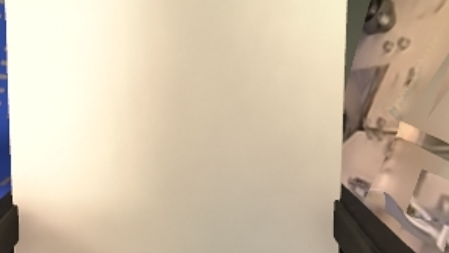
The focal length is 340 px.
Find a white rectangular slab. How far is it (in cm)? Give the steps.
Position in the image: (150, 167)
Endpoints: (8, 52), (344, 52)
Size in pixels = 344 - 8 = 336 px
Actual size ≈ 8.3 cm
Distance = focal length * actual size / size in pixels = 340 * 8.3 / 336 = 8.4 cm
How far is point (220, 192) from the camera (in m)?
0.09
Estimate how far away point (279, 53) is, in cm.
8.3
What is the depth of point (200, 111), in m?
0.08
